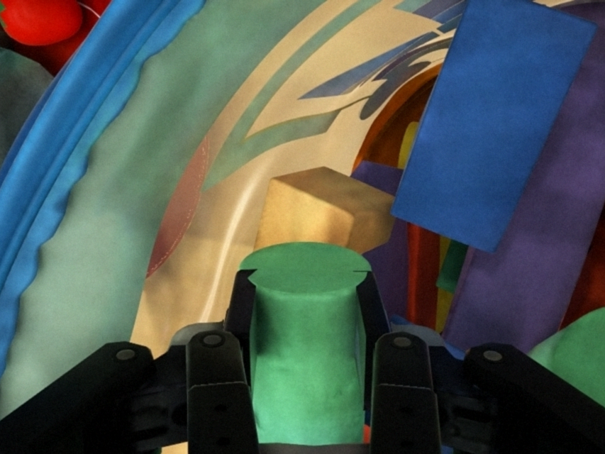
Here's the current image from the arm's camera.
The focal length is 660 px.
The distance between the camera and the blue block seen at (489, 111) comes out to 0.196 m.
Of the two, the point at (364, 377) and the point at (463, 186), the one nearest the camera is the point at (364, 377).
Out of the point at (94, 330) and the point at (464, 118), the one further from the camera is the point at (464, 118).
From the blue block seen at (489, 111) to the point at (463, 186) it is 0.024 m.
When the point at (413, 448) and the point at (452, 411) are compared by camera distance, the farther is the point at (452, 411).
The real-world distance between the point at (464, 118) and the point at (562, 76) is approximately 0.029 m.
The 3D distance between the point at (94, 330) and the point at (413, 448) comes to 0.088 m.
